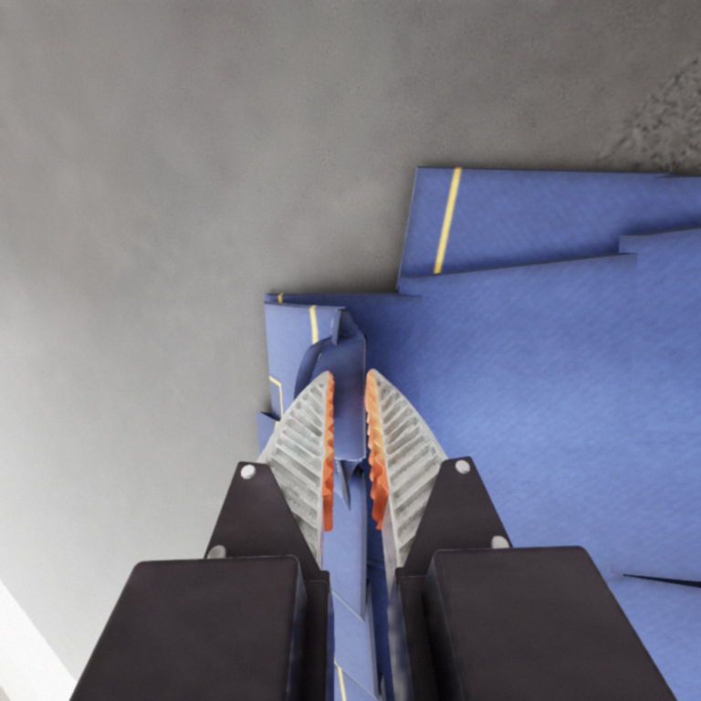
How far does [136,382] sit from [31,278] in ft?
0.443

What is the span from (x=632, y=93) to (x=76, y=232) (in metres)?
0.315

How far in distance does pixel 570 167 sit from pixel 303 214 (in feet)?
0.366

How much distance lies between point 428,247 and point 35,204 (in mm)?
298

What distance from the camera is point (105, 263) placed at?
21.7cm

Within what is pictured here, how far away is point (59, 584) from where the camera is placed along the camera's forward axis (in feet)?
1.199

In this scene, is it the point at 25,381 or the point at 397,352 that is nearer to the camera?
the point at 397,352

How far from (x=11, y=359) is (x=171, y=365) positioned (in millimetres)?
218

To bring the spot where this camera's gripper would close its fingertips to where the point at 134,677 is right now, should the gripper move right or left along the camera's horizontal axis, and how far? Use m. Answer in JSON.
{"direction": "left", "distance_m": 0.021}

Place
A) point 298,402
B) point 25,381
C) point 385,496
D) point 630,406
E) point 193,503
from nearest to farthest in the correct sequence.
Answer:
point 385,496 → point 298,402 → point 630,406 → point 193,503 → point 25,381

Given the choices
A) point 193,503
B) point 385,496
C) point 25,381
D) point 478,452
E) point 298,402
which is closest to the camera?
point 385,496

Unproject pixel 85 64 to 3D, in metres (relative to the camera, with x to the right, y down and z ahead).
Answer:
(-0.161, -0.173, 0.186)

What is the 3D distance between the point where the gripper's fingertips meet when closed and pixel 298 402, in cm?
2.2

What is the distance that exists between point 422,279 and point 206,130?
0.143 meters

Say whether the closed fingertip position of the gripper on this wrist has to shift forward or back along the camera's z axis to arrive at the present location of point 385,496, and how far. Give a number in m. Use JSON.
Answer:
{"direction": "back", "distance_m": 0.039}

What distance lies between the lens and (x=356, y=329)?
107mm

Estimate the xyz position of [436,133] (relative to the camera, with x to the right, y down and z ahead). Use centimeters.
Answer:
(3.5, -8.8, 12.5)

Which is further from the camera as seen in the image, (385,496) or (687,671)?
(687,671)

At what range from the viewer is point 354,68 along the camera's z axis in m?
0.131

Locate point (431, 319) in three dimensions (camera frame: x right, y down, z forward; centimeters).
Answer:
(3.5, -1.3, 13.2)

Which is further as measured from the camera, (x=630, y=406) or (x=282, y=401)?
(x=282, y=401)

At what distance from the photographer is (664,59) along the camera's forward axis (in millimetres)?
98

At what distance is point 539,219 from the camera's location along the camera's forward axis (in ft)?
0.374

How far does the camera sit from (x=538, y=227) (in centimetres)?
11.5

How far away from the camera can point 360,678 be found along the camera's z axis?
0.566 feet

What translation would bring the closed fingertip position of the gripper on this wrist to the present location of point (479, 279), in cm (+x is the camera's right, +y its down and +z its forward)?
(5.1, -4.1, 1.8)

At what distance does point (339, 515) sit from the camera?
0.470 feet
